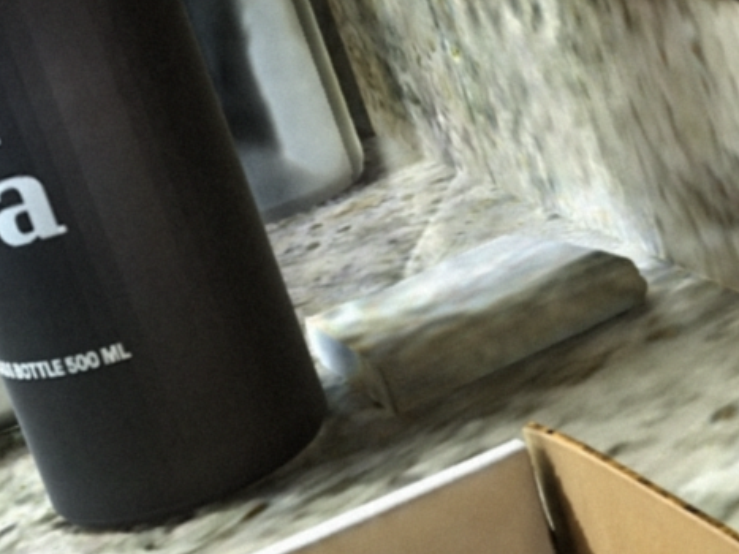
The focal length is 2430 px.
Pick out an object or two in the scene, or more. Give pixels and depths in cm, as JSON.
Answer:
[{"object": "small grey block", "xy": [401, 331], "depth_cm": 59.2}]

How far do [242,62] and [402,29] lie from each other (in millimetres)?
52

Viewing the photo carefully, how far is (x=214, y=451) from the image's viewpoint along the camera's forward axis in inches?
21.71

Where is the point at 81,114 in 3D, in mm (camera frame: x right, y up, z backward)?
(-63, 35, -529)

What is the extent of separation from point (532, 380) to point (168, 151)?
10.0cm

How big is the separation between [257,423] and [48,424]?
48 mm

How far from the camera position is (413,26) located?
29.49 inches

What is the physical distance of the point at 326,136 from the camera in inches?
31.08

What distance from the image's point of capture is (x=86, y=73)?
52.8cm

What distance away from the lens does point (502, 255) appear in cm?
62.1

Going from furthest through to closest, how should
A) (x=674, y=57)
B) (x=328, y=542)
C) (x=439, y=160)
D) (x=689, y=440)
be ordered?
(x=439, y=160) → (x=674, y=57) → (x=689, y=440) → (x=328, y=542)

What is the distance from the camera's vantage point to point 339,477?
0.55 m

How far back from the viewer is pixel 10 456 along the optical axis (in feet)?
2.12

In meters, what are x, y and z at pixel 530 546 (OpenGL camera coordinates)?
(0.027, -0.046, -0.413)

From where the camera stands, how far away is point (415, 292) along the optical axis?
0.62 meters

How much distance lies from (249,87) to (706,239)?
0.24 m

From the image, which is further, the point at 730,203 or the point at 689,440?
the point at 730,203

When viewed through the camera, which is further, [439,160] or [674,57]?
[439,160]
